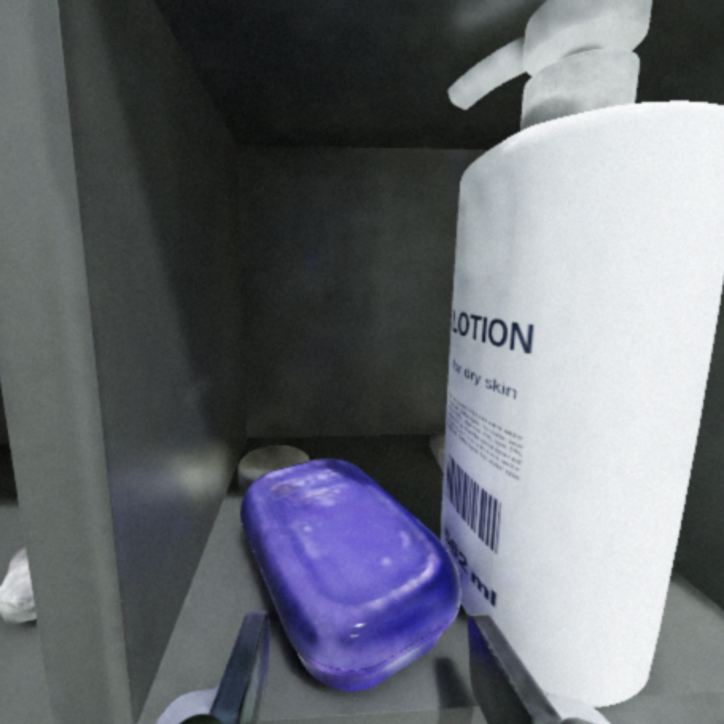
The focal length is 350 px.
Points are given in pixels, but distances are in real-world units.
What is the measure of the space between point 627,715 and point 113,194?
233 mm

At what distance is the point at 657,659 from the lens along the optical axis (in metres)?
0.155

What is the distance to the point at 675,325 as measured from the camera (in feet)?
0.333

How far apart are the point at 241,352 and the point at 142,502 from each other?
0.168 metres

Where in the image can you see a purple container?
(323, 677)

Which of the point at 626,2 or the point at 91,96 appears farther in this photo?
the point at 626,2

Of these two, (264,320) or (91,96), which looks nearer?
(91,96)

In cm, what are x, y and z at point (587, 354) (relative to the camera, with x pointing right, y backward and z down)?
(5.9, -10.4, -0.5)

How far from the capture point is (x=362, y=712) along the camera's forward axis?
127 millimetres

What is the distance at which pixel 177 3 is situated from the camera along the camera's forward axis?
0.347ft

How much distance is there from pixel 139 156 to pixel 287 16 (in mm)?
78

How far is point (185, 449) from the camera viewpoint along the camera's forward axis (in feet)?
0.496

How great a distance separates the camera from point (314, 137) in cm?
23.1

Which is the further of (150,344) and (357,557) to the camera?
(357,557)

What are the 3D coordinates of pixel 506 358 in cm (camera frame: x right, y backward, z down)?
(4.4, -12.1, -0.4)

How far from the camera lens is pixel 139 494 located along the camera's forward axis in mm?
110

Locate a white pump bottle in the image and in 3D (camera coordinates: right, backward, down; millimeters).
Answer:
[615,271], at (63, -97, -26)

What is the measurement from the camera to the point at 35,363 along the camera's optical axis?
81 mm
